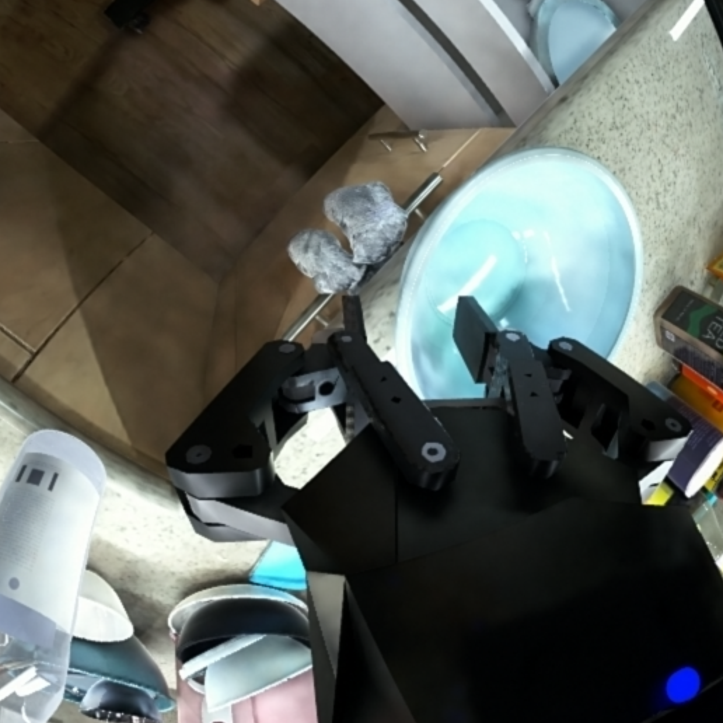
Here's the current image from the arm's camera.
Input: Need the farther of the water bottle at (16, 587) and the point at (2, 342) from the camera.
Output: the point at (2, 342)
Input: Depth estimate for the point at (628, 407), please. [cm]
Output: about 9.4 cm
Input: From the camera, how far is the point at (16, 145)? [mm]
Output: about 519 mm
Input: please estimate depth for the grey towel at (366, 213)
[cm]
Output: about 32.2 cm
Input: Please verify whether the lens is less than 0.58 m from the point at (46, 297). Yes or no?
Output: yes
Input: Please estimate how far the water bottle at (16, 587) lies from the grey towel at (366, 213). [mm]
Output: about 370 mm
